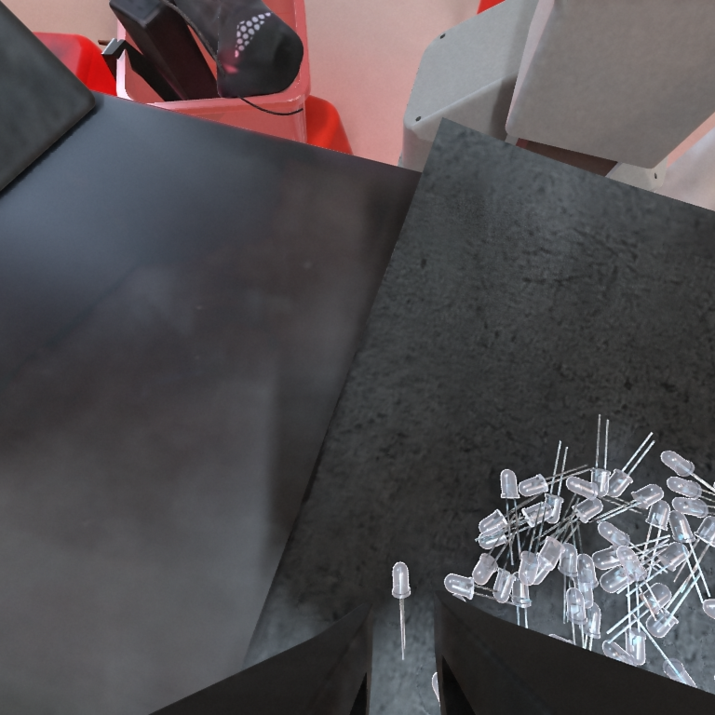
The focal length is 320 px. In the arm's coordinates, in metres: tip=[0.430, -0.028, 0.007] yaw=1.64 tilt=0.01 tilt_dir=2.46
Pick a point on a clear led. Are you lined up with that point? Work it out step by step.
Clear led: pixel (399, 570)
Where the gripper would land: (402, 596)
Error right in the image ≈ -0.001 m
Error up in the image ≈ 0.006 m
Image right, in the arm's axes = (cos(yaw), sin(yaw)) = (cos(1.64), sin(1.64)) = (-0.069, 0.998)
Image up, in the arm's axes = (-sin(yaw), cos(yaw)) = (-0.998, -0.069)
Move = error right × image right + error up × image up = -0.001 × (-0.069, 0.998) + 0.006 × (-0.998, -0.069) = (-0.006, -0.001) m
Target = tip + move = (0.430, -0.028) + (-0.006, -0.001) = (0.424, -0.029) m
Length of the move = √((-0.006)² + (-0.001)²) = 0.006 m
Lined up (within 0.02 m)? 0.006 < 0.02, so yes
